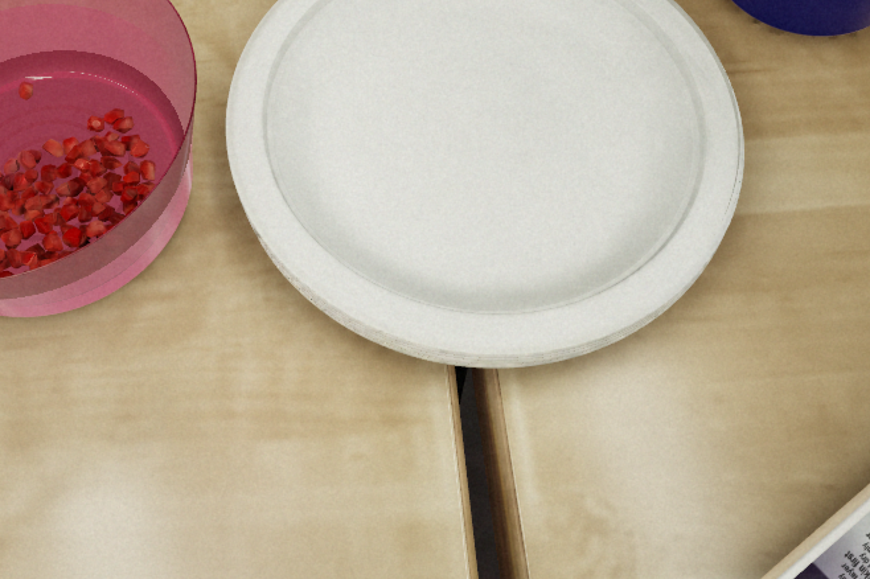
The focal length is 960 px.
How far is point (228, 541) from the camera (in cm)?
26.4
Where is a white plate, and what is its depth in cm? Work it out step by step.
Pixel: (481, 180)
Opposite edges: (227, 146), (744, 146)
Apparent size = 744 - 227 = 517 px
Actual size ~ 15.2 cm
Distance from the camera = focal length * actual size / apparent size = 960 * 15.2 / 517 = 28.2 cm
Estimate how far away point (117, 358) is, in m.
0.289
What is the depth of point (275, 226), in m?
0.272
